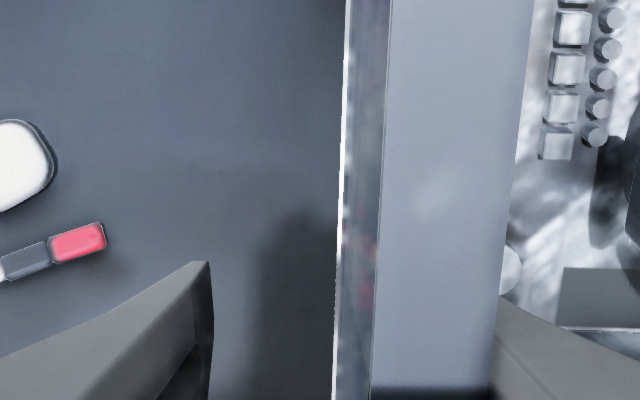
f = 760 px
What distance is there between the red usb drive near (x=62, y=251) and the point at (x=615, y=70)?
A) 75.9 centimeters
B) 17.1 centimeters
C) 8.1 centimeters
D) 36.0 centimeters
D)
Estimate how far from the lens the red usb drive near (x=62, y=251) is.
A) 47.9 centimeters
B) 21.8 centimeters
A)
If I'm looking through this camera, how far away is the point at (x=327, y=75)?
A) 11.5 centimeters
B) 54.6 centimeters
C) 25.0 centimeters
B)
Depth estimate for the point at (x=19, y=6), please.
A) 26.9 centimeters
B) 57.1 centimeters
B)
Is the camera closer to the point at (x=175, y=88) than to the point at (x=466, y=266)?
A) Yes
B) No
B)
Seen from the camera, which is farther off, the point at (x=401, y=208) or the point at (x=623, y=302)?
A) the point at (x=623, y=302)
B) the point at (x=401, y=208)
A)
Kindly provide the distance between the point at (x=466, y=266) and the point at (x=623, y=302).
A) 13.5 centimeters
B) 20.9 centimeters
B)
